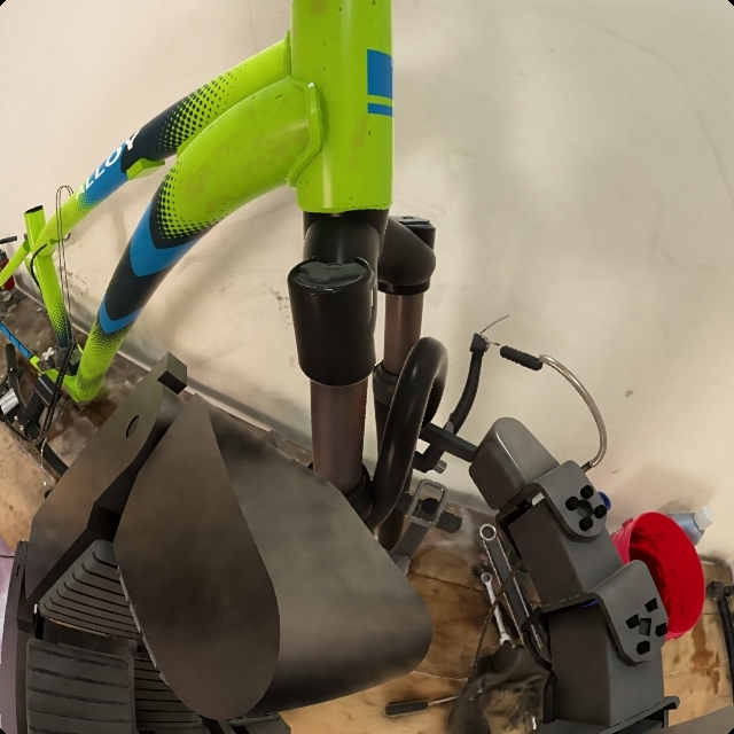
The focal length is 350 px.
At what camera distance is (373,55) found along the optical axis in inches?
4.41

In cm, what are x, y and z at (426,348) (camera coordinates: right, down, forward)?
(3.2, -1.0, 19.0)

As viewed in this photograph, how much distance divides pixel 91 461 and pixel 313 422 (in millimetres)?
131

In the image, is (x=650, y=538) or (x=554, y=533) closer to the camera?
(x=554, y=533)

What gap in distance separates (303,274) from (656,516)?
1.953 feet

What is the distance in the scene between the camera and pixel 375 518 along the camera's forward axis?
7.93 inches

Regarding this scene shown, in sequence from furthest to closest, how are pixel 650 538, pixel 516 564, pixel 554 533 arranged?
pixel 650 538, pixel 516 564, pixel 554 533

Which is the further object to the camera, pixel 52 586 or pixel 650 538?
pixel 650 538

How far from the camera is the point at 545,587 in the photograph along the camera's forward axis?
0.084 meters

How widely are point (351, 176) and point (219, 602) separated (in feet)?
0.520

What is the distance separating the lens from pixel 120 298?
0.827 feet

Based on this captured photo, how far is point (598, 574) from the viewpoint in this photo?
0.233 feet

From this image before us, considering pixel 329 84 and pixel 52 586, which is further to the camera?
pixel 329 84

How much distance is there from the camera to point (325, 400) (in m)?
0.155

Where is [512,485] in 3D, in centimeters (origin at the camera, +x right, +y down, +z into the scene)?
(4.2, 3.5, 9.4)

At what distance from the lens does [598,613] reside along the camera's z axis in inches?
2.49

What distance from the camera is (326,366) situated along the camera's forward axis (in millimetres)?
137

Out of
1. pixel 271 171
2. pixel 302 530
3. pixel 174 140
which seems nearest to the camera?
pixel 302 530

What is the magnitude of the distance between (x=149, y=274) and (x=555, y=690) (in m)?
0.327

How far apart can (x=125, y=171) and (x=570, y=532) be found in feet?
1.099

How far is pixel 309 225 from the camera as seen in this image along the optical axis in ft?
0.539

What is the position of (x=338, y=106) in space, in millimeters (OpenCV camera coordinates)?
(-12, -111, 122)
